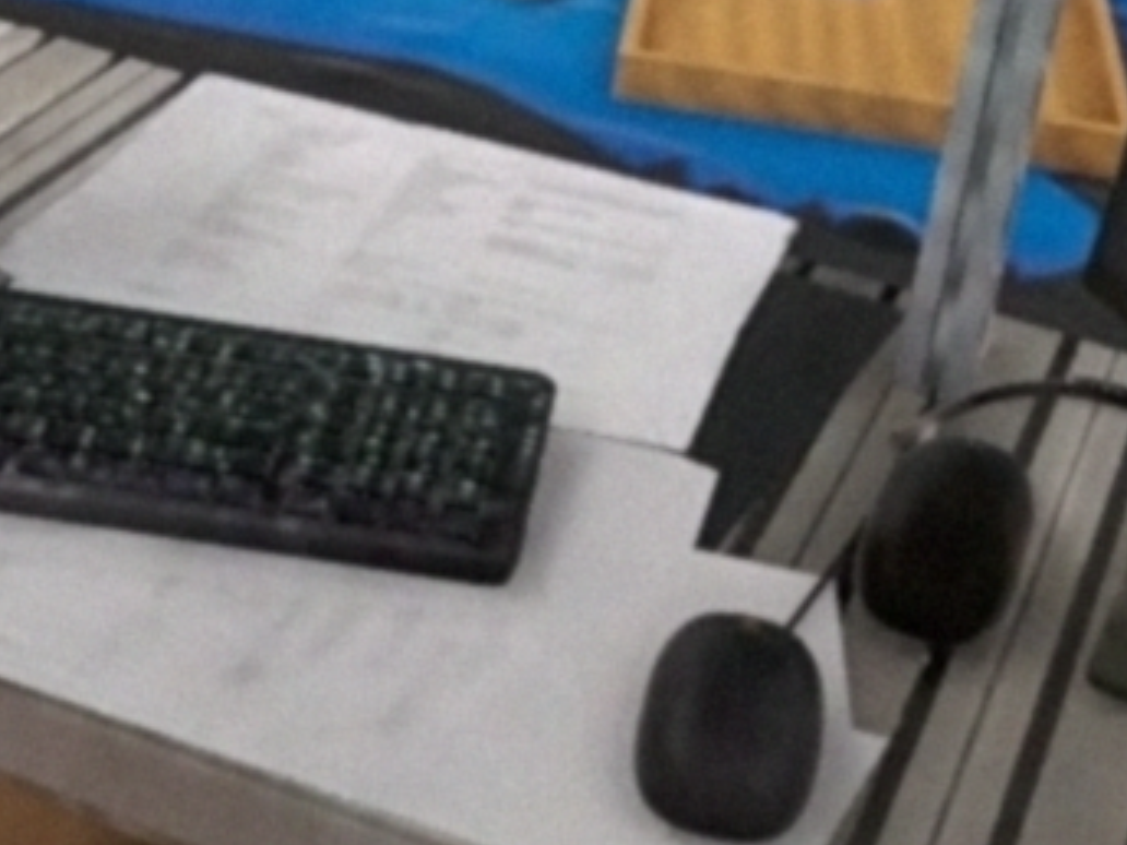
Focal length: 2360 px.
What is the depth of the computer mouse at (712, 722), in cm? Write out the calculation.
True span ≈ 5.7 cm
Opposite edges: (642, 705), (821, 750)
Apparent span = √((821 − 642)² + (750 − 705)²) = 185 px
Depth = focal length × true span / apparent span = 2360 × 5.7 / 185 = 72.7 cm
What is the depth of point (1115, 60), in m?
1.246
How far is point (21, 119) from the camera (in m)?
1.106
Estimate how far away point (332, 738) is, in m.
0.743
